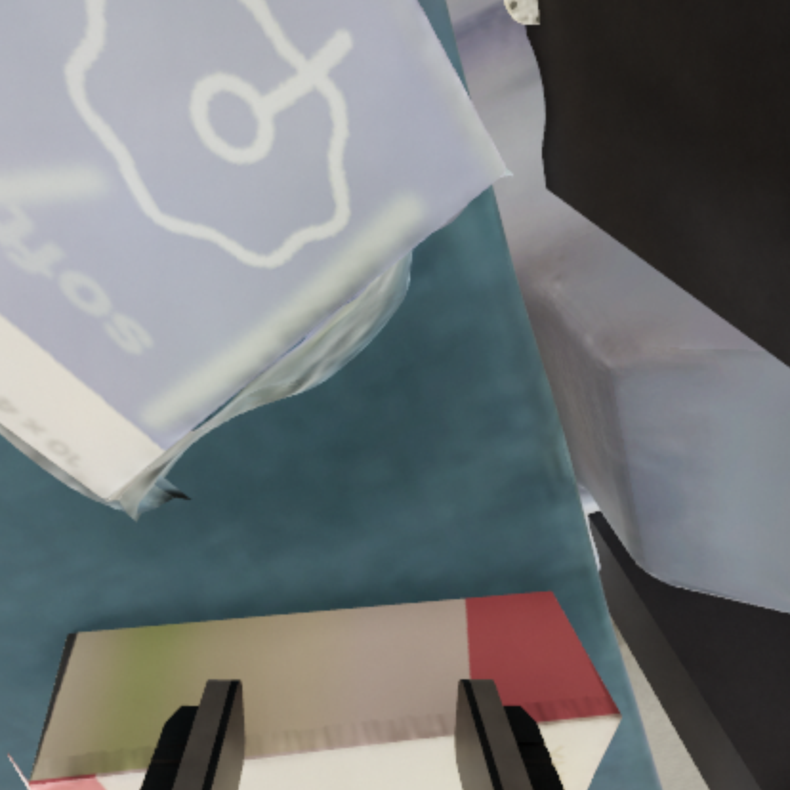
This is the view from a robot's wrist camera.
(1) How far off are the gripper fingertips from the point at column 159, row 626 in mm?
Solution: 78 millimeters
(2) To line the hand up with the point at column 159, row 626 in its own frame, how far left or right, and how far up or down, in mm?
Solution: left by 56 millimeters, then down by 12 millimeters
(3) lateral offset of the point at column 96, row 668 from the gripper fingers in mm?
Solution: left by 70 millimeters
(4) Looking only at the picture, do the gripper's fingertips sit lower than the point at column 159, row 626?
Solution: yes
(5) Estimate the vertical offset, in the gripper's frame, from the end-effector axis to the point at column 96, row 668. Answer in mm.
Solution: down by 16 millimeters
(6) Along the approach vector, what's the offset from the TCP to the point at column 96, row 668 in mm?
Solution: 40 millimeters
